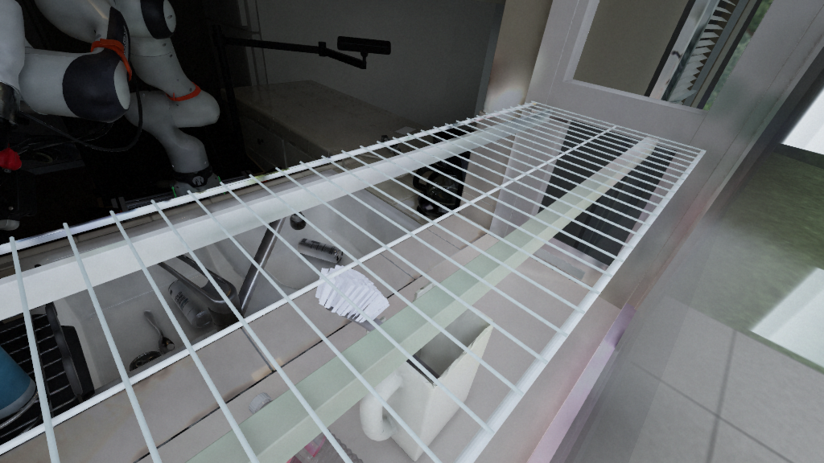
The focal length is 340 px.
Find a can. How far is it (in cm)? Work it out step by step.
Position in the image: (328, 249)
Opposite edges: (296, 243), (341, 256)
Span in pixels = √((341 - 296)² + (256 - 243)²) = 47 px
Real span ≈ 16.3 cm
Distance = focal length · real span / span in pixels = 340 · 16.3 / 47 = 117.9 cm
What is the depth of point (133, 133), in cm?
173.9
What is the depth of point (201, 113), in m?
1.072
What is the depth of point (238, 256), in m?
0.846
